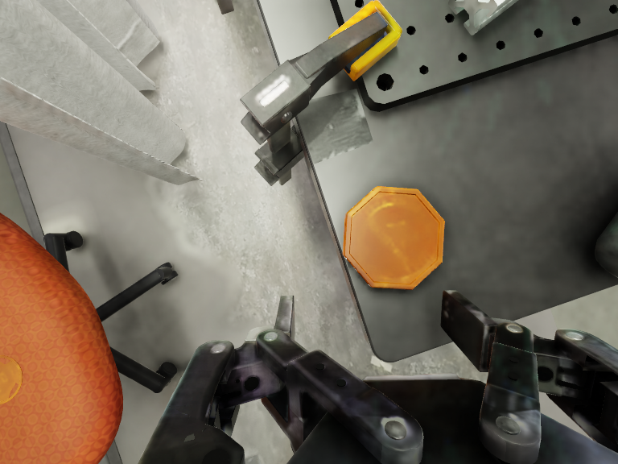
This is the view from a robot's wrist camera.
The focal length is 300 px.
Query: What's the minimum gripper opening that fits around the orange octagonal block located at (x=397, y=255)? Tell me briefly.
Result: The width of the orange octagonal block located at (x=397, y=255) is 2.5 inches.
